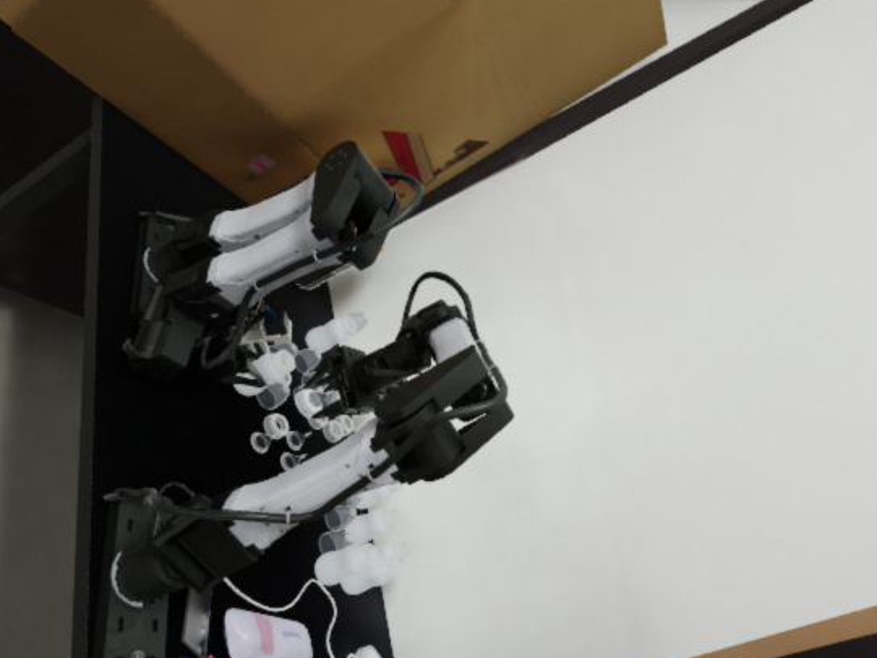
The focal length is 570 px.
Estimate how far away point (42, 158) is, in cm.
147.6
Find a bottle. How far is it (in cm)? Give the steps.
Pixel: (360, 556)
Opposite edges: (316, 574), (375, 550)
Apparent size = sqrt((375 - 316)^2 + (574 - 550)^2) = 64 px
Actual size: about 10.2 cm
Depth = focal length * actual size / apparent size = 570 * 10.2 / 64 = 90.8 cm
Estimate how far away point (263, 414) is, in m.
0.973
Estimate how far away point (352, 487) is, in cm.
57.6
